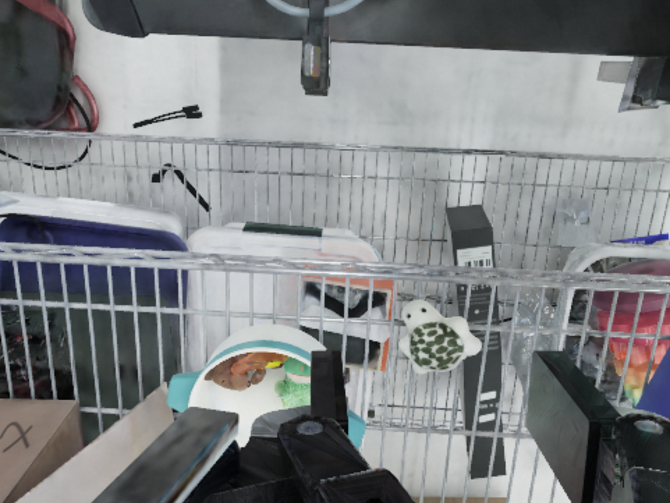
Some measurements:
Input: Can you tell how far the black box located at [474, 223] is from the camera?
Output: Maybe 41.1 inches.
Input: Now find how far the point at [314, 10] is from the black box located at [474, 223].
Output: About 26.5 inches, straight-line.
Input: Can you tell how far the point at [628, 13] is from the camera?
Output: 17.8 inches from the camera.
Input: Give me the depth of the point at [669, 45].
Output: I'd estimate 18.0 inches.
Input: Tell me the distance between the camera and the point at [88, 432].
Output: 40.1 inches or so.
